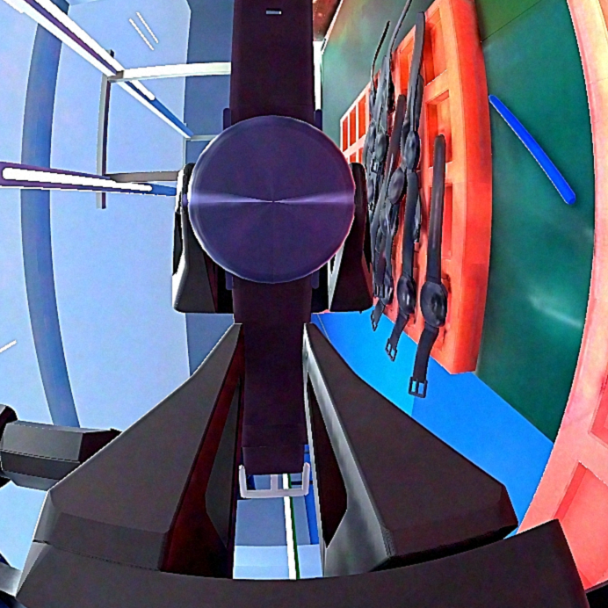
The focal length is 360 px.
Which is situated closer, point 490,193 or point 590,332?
point 590,332

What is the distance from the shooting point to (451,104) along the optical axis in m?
0.257

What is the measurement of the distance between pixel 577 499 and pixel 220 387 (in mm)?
209

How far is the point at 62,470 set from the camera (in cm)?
35.2

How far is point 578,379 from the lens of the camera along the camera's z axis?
0.484ft

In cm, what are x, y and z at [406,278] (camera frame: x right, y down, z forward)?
(11.2, -2.5, 38.8)

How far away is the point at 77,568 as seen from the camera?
0.029 meters

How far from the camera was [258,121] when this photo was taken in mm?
84

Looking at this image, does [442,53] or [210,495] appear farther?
[442,53]

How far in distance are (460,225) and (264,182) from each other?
230 mm

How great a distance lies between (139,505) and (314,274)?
0.077m

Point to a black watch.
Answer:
[272, 255]

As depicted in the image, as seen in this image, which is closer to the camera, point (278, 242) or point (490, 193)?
point (278, 242)

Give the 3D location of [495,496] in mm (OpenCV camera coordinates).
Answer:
(25, 27, 40)

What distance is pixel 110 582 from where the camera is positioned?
29mm

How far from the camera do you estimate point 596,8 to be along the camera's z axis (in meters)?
0.089

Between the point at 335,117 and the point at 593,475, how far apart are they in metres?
0.963

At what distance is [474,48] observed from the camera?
0.748ft
